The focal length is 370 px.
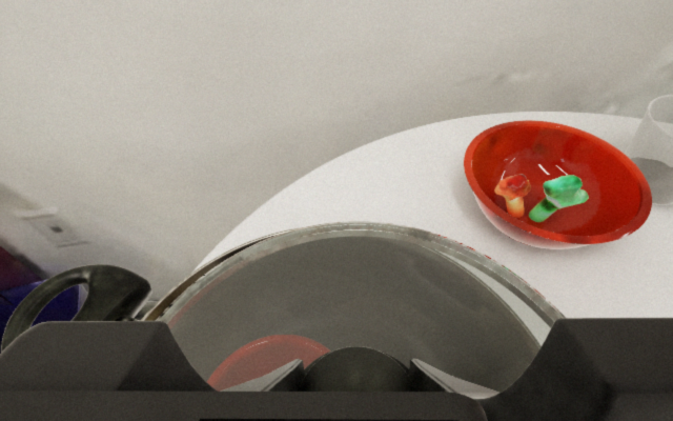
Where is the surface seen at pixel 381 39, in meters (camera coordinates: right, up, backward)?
(0.073, 0.279, -0.607)

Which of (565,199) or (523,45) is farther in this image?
(523,45)

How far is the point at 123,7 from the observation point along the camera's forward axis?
52.3cm

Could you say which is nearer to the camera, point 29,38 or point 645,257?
point 645,257

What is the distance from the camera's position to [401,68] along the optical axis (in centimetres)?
65.2

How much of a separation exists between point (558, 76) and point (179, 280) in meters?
1.043

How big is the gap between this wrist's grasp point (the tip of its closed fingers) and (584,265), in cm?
30.7

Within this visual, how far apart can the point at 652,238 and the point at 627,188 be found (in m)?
0.065

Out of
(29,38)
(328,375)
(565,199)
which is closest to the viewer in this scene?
(328,375)

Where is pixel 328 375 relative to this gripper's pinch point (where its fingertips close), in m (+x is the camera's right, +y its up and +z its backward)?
(-0.010, 0.005, 0.019)

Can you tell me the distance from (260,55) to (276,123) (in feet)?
0.442

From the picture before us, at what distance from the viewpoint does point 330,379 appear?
13.3 centimetres

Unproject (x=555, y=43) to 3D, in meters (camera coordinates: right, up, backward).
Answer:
(0.386, 0.294, -0.656)

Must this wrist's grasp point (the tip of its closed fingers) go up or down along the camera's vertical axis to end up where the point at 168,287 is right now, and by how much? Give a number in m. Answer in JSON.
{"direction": "down", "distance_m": 0.160}

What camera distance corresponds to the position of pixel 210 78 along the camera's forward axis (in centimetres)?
61.8

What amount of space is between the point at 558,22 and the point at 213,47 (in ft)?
1.873

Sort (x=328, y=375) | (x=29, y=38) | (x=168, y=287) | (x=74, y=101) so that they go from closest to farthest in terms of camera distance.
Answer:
1. (x=328, y=375)
2. (x=29, y=38)
3. (x=74, y=101)
4. (x=168, y=287)

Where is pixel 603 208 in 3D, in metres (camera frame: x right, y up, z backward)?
(0.265, 0.002, -0.370)

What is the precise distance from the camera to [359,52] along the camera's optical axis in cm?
61.8

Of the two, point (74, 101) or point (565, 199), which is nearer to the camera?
point (565, 199)

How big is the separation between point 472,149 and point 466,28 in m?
0.340

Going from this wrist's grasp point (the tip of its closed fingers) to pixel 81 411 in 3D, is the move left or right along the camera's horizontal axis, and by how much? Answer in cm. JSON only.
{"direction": "left", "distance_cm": 3.3}

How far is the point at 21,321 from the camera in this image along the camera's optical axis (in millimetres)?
214

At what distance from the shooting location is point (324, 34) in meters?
0.588

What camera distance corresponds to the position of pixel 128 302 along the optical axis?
0.768ft

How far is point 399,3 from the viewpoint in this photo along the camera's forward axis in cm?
56.9

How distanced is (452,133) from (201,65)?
408 mm
